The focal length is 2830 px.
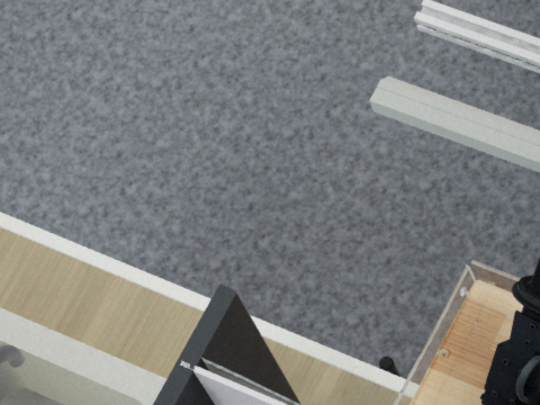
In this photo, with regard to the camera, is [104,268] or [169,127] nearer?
[104,268]

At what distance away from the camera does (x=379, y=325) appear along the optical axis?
278.4 cm

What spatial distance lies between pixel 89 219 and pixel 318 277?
25.7cm

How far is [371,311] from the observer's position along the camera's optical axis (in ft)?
9.164

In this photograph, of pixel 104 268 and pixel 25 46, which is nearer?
pixel 104 268

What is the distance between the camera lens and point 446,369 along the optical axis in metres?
2.090

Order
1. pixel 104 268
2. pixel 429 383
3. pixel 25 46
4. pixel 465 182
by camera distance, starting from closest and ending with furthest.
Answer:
pixel 429 383 < pixel 104 268 < pixel 465 182 < pixel 25 46

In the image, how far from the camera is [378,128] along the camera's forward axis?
2881 mm

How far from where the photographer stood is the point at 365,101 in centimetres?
289.8

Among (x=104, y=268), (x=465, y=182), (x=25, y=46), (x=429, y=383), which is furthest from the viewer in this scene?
(x=25, y=46)

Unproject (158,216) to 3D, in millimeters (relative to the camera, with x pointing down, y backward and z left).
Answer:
(14, -2894, 115)

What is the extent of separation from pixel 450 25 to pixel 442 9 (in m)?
0.016

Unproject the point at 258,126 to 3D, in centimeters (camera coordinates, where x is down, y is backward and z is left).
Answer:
(-7.8, -291.4, 1.2)

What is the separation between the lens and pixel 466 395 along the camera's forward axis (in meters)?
2.078

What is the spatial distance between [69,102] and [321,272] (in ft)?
1.153

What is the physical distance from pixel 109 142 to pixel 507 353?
115.6 centimetres

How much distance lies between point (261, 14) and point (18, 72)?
0.880ft

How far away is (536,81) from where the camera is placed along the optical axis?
286.4cm

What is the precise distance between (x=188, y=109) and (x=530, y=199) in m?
0.381

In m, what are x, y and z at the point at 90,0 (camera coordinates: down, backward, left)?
(-0.216, -3.028, 0.192)

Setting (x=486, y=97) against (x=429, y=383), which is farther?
(x=486, y=97)

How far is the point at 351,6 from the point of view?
2952 millimetres

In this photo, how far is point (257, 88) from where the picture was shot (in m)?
2.934
